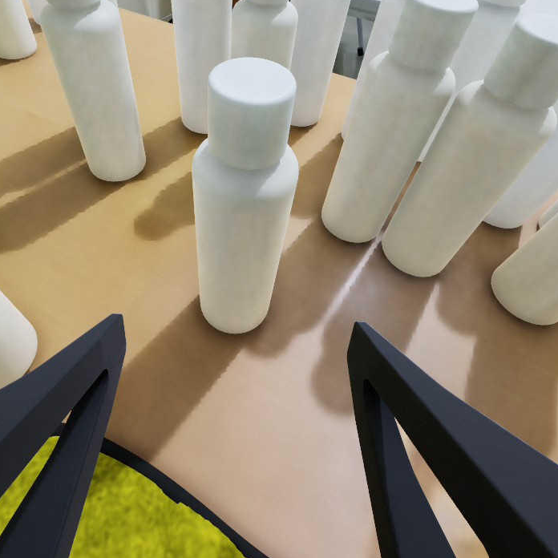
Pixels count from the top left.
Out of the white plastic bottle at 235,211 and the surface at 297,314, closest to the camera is the white plastic bottle at 235,211.
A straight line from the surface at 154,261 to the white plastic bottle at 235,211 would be eleven centimetres long.
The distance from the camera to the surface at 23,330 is sixteen centimetres.
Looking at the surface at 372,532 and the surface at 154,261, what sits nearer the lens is the surface at 372,532.
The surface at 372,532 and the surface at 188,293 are thirteen centimetres apart.
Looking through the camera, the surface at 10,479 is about six centimetres away.
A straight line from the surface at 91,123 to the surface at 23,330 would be twelve centimetres long.
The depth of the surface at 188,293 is twenty-one centimetres.
